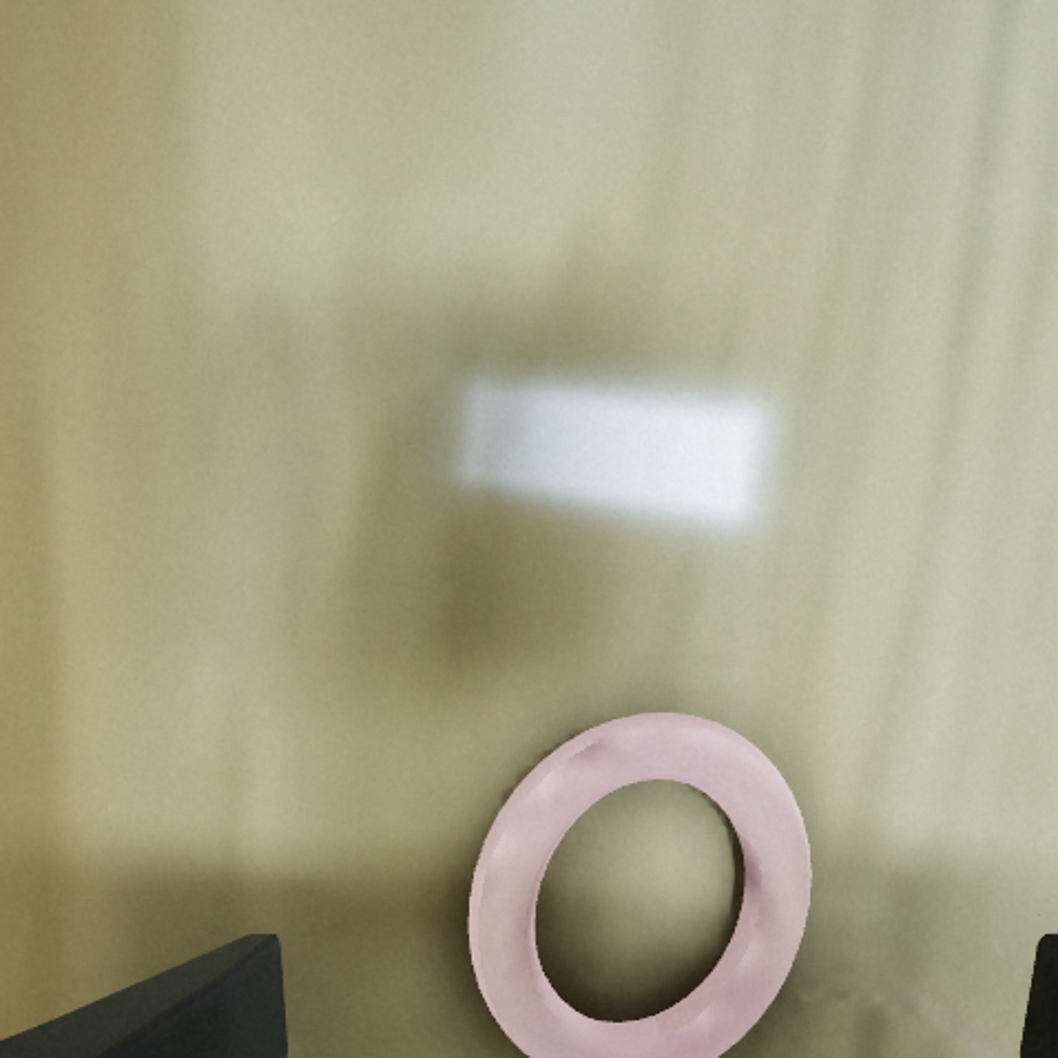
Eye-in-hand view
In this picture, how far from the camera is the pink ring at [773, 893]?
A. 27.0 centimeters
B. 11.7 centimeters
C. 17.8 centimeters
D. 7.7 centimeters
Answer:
B.
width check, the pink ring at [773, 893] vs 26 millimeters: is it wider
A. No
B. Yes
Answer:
B.
